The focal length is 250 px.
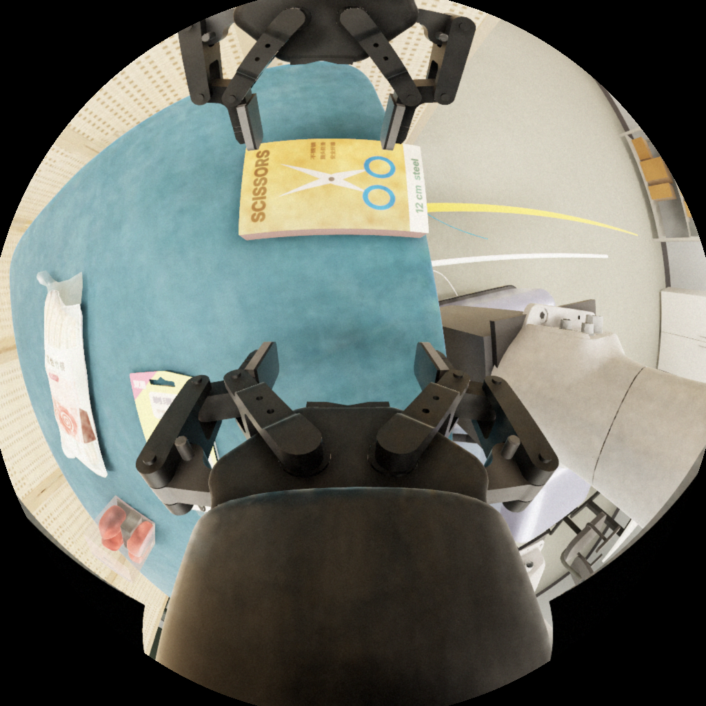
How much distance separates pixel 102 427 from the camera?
20.5 cm

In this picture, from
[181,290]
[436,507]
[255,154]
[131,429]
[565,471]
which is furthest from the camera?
[565,471]

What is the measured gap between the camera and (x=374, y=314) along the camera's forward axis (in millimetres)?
212

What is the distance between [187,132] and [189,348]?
0.772ft

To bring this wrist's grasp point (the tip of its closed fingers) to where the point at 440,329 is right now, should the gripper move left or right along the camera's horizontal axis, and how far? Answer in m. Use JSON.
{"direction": "right", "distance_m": 0.084}

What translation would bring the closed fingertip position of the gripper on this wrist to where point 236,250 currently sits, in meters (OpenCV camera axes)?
(-0.096, -0.088, 0.032)

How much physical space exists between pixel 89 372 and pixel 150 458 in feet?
0.980

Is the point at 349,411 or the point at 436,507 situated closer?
the point at 436,507

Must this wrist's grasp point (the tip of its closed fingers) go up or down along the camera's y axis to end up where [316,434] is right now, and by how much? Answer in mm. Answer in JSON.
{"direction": "down", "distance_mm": 22}

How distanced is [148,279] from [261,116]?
19.8cm

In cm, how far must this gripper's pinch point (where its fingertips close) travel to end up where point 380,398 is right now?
8.8

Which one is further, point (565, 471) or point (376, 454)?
point (565, 471)

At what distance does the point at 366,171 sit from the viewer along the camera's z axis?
16.7cm

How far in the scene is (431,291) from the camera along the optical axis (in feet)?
0.698

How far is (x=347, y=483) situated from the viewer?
0.059 metres

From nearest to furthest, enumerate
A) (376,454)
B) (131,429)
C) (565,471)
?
(376,454)
(131,429)
(565,471)

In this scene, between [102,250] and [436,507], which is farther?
[102,250]

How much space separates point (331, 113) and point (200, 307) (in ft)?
0.743

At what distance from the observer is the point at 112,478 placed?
22.1 centimetres

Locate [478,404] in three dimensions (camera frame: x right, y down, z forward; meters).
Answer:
(0.057, 0.023, 0.104)

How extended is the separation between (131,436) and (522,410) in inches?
14.61

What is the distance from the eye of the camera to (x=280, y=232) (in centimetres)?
17.7

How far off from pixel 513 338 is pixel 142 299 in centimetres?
37.9

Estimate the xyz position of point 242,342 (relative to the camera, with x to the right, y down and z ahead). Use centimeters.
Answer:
(-9.7, -0.9, 20.6)

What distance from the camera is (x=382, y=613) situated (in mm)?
15

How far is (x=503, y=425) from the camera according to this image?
8.1 cm

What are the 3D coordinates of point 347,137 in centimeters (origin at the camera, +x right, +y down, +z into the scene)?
(-0.5, -20.1, 17.5)
